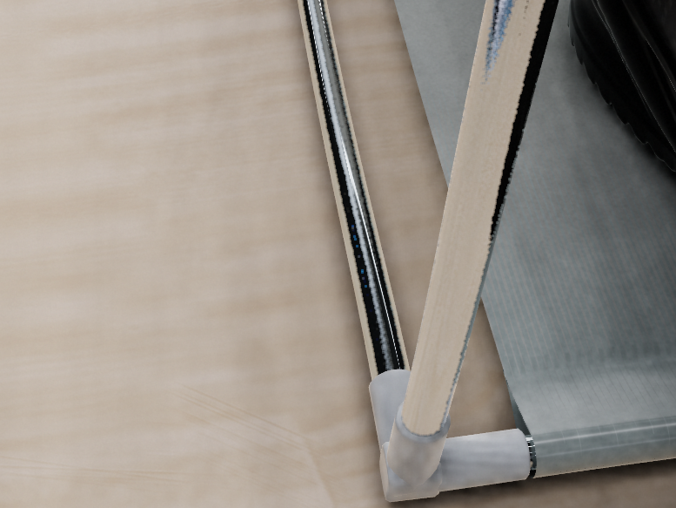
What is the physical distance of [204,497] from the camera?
0.834 ft

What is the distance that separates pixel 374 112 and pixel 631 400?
126mm

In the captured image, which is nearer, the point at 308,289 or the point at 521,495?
the point at 521,495

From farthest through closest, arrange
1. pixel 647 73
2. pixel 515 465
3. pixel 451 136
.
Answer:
1. pixel 451 136
2. pixel 647 73
3. pixel 515 465

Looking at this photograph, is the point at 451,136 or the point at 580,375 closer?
the point at 580,375

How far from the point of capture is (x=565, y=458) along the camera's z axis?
0.826ft

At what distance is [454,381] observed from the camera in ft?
0.718

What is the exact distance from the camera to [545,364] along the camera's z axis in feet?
0.893

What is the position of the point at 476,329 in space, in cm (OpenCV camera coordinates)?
(3.7, 2.0, 28.7)

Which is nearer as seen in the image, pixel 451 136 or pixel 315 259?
pixel 315 259

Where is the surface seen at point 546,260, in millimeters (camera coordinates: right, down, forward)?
(57, 2, 294)

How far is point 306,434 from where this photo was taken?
0.266m

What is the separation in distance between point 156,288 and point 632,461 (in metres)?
0.132

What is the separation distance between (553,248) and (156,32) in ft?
0.511

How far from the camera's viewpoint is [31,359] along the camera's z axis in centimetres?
27.8

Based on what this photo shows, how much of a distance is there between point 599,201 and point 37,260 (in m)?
0.160

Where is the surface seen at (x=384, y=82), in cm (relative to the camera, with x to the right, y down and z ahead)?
(1.5, -5.5, 34.8)

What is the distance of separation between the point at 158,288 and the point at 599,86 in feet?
0.480

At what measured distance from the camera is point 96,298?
29.1cm

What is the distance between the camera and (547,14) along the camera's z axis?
14.8cm

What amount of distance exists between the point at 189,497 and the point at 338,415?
0.043 meters

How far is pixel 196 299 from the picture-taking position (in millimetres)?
292

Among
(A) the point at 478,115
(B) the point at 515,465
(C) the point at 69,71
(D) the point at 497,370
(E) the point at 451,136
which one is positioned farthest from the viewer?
(C) the point at 69,71
